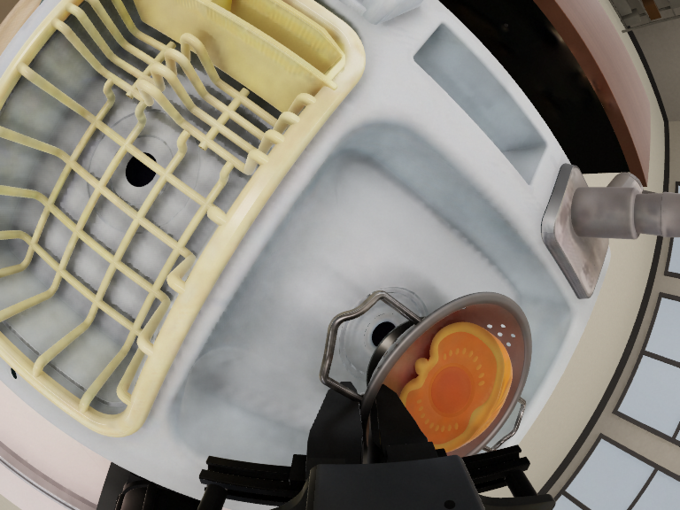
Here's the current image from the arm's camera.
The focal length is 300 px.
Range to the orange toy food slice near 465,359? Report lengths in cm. 11.5 centimeters
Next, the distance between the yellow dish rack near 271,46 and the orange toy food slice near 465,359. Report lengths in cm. 14.3 centimeters
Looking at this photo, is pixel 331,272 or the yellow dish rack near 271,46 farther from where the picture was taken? Pixel 331,272
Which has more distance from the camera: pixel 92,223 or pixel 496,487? Pixel 92,223
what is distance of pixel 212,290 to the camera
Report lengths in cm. 9.1 centimeters
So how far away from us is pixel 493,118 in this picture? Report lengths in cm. 14.5 centimeters
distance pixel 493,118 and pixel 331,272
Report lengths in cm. 13.2 centimeters
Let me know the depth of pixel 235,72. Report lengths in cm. 10.7 centimeters
